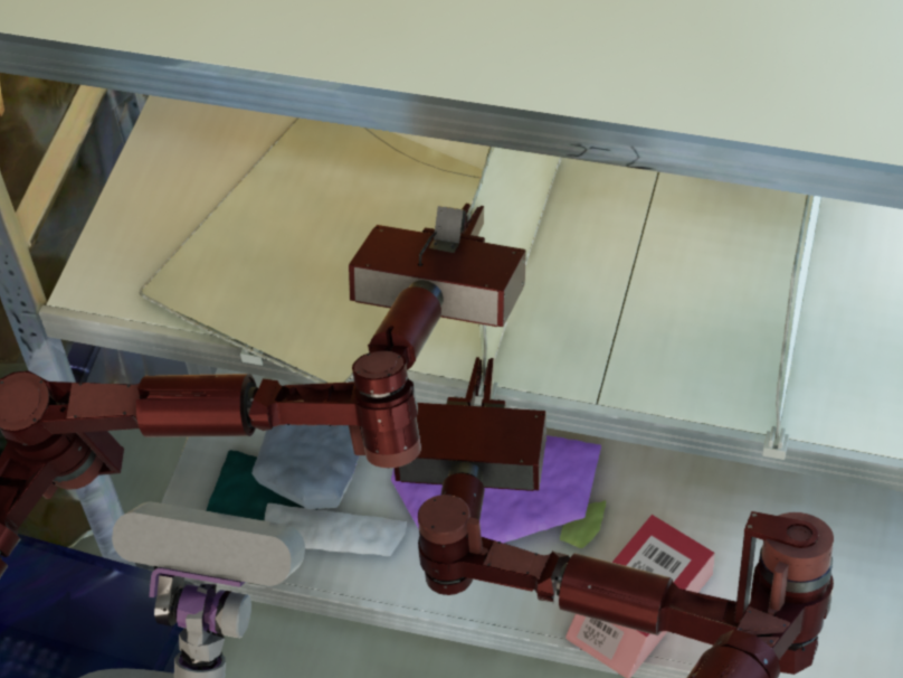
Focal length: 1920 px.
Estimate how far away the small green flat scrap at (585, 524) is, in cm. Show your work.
True size ≈ 7.9 cm
Edge pixels: (565, 542), (604, 510)
Apparent size = sqrt((604 - 565)^2 + (542 - 510)^2) = 50 px
Depth = focal length * true size / apparent size = 1920 * 7.9 / 50 = 303.4 cm
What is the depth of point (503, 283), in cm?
189.1
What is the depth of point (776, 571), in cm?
178.9
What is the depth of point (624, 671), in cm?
268.6
